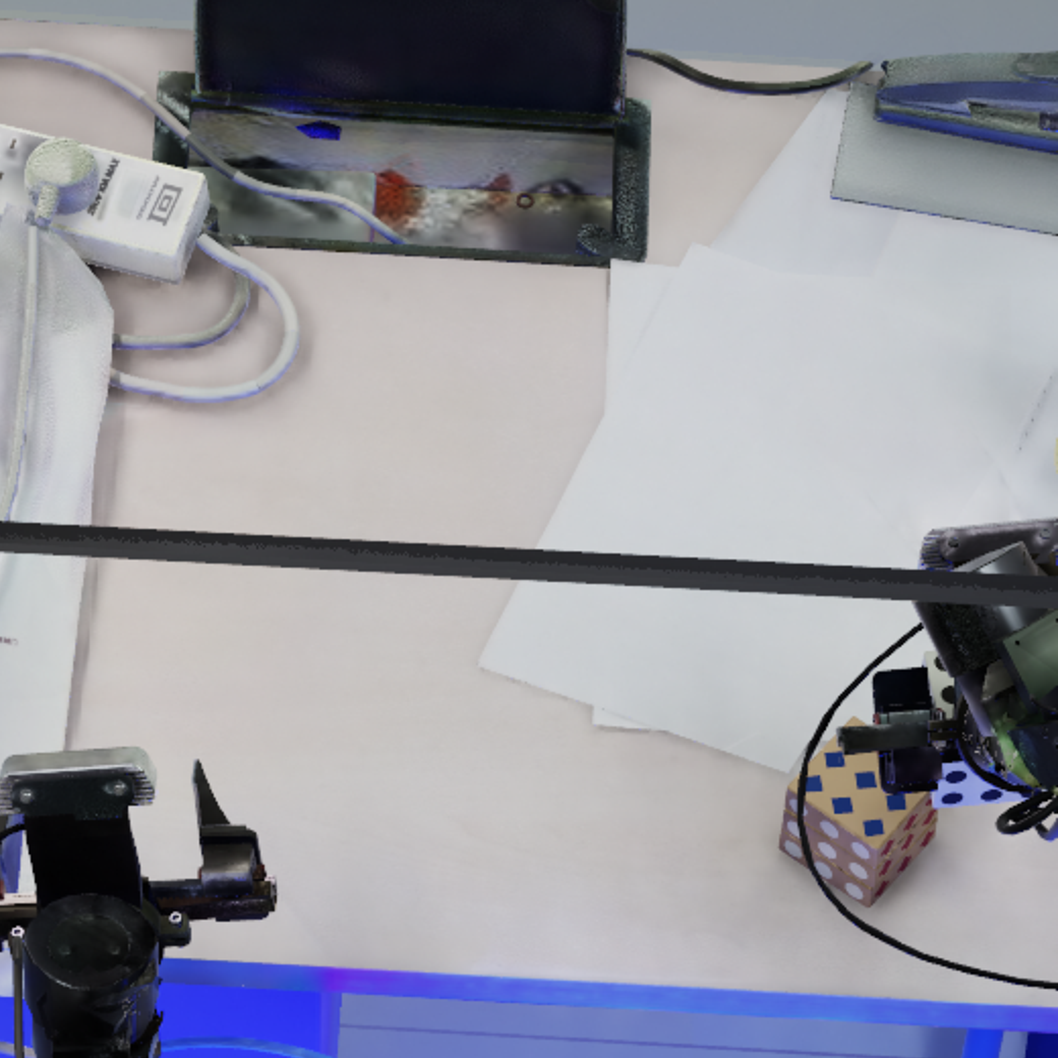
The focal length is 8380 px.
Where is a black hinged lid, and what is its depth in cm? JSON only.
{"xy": [259, 57], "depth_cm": 450.6}
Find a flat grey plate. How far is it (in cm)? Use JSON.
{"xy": [1008, 198], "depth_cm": 447.7}
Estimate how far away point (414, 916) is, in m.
4.213
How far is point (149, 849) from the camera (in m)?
4.237
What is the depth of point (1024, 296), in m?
4.441
